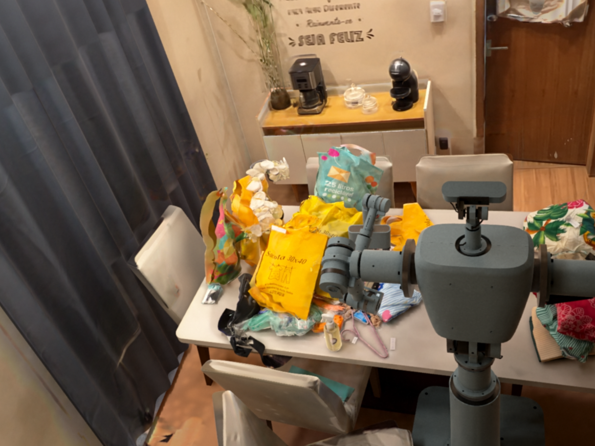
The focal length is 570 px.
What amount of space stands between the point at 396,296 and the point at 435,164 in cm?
78.1

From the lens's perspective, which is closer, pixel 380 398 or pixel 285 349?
pixel 285 349

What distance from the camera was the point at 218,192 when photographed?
8.330 ft

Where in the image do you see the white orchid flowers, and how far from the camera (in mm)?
(269, 218), 2458 mm

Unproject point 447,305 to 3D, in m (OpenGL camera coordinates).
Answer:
(0.403, -0.221, -1.543)

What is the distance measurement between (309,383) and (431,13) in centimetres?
249.6

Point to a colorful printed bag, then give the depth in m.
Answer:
[223,243], 2.445 m

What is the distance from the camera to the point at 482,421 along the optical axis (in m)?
1.88

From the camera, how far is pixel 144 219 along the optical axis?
2927 mm

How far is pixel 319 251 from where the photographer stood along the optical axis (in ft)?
7.63

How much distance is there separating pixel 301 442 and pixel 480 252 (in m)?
1.71

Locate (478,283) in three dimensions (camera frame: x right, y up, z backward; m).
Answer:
(0.460, -0.153, -1.457)

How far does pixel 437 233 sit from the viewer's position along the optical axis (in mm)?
1558

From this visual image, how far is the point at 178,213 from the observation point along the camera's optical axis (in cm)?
287.2

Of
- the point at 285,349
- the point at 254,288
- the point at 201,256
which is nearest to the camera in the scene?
the point at 285,349

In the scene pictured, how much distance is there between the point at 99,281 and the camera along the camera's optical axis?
2602mm

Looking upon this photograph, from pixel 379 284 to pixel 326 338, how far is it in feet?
1.14

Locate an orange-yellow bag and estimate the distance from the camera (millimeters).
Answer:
(245, 212), 2435 millimeters

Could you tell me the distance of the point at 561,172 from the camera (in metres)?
3.95

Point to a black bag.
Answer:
(247,309)

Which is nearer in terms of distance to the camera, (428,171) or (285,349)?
(285,349)
